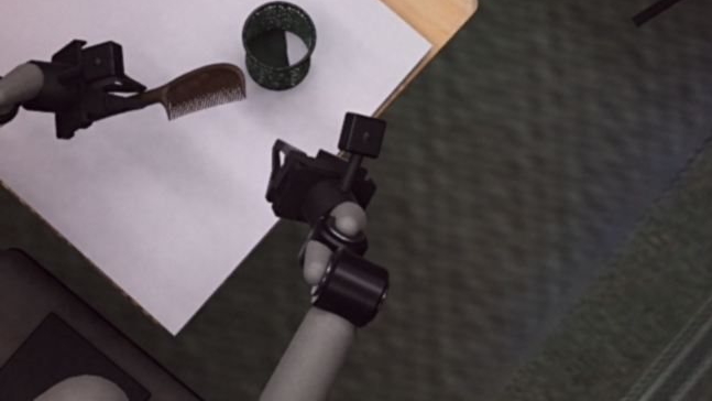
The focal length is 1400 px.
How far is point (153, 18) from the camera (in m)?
1.79
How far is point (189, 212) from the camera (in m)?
1.74
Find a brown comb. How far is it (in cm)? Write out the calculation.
Position in the image: (186, 87)
Endpoints: (182, 73), (192, 108)
Size in pixels = sqrt((192 - 182)^2 + (108 - 73)^2) = 36 px
Actual size: about 4.3 cm
Distance = focal length * actual size / size in pixels = 1400 * 4.3 / 36 = 167.2 cm
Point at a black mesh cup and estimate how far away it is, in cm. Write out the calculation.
Position in the image: (267, 52)
Endpoints: (243, 46), (314, 46)
Size in pixels = 314 - 243 = 71 px
Actual size: about 8.6 cm
Distance = focal length * actual size / size in pixels = 1400 * 8.6 / 71 = 169.6 cm
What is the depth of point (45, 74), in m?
1.55
